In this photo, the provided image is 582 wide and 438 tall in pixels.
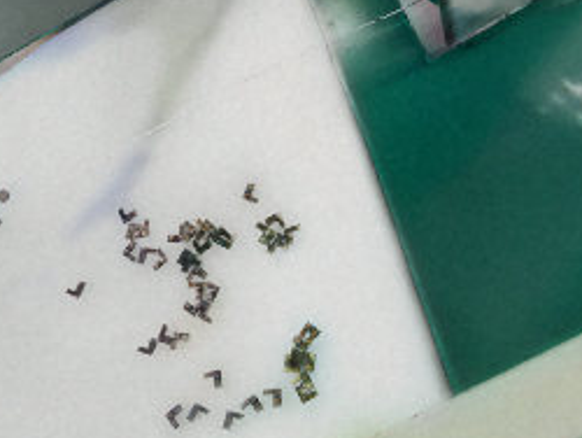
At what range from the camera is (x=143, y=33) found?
27.08 inches

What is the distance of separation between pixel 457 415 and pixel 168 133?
24.7 centimetres

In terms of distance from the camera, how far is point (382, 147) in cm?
60.0

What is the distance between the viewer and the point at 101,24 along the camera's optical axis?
27.68 inches

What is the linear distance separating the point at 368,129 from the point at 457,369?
146 millimetres

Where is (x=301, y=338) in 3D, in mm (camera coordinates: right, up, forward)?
(6, -64, 582)

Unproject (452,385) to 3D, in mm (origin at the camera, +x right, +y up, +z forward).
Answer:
(82, -84, 546)

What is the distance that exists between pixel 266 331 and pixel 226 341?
2.4cm

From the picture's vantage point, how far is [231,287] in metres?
0.611

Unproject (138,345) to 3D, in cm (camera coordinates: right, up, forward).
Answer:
(-8.5, -7.1, 62.3)

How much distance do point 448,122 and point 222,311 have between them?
163 millimetres

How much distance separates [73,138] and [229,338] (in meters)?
0.174

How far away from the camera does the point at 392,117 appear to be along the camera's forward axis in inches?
23.76

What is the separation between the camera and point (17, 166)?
69.5 cm

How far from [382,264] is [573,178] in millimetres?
111

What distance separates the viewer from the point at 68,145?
685mm

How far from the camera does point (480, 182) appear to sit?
0.571m

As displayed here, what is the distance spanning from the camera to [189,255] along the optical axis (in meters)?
0.624
